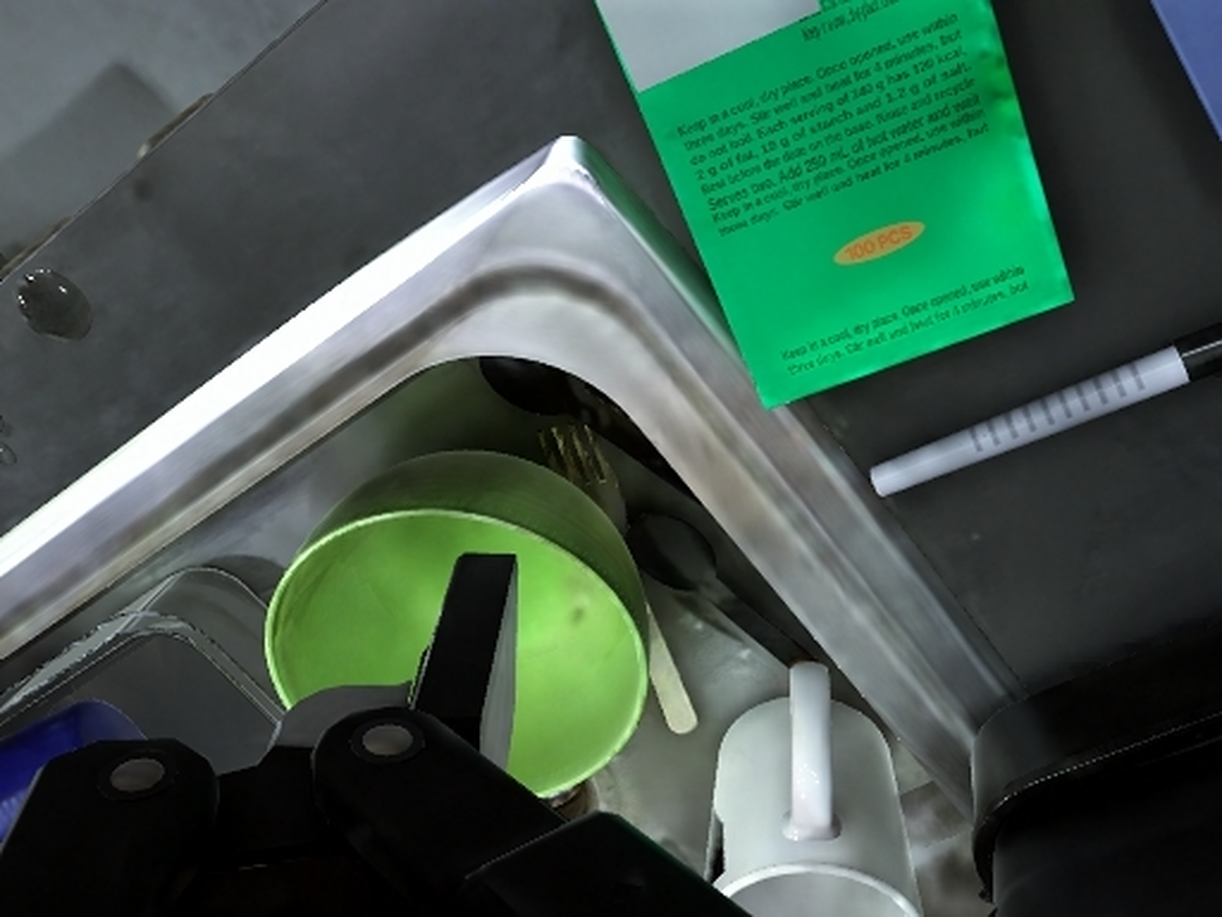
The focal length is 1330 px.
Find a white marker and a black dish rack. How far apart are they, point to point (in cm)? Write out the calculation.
White marker: pixel (1111, 388), depth ≈ 35.2 cm
Black dish rack: pixel (1027, 746), depth ≈ 38.7 cm
Offset in the image plane ≈ 10.3 cm
Depth offset = 38.7 − 35.2 = 3.5 cm
Straight-line distance = √(offset in the image plane² + depth offset²) = √(10.3² + 3.5²) = 10.9 cm
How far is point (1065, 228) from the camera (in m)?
0.342
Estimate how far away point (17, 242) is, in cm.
133.9
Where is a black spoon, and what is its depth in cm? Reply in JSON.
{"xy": [676, 557], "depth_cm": 55.6}
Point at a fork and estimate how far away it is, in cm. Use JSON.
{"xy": [602, 497], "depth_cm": 54.6}
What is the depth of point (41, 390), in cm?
39.7
